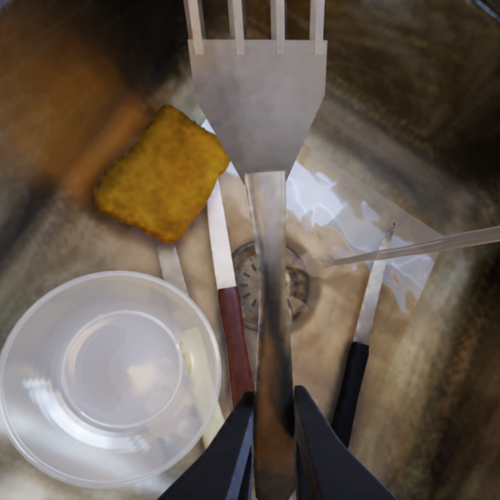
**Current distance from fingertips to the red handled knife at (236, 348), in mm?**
131 millimeters

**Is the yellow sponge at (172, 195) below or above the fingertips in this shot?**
Above

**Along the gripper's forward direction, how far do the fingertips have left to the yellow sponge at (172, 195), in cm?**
13.1 centimeters

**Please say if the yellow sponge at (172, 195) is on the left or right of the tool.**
Left

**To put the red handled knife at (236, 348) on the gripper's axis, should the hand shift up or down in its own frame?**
Down

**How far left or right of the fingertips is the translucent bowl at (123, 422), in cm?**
10.1 centimeters to the left

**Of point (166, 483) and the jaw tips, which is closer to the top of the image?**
The jaw tips

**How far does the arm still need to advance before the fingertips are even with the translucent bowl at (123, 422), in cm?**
8.4 centimeters

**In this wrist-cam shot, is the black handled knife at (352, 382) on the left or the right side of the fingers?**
Right

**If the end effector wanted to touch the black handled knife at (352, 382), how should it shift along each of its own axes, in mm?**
57 millimeters to the right, then 96 millimeters down, then 118 millimeters forward

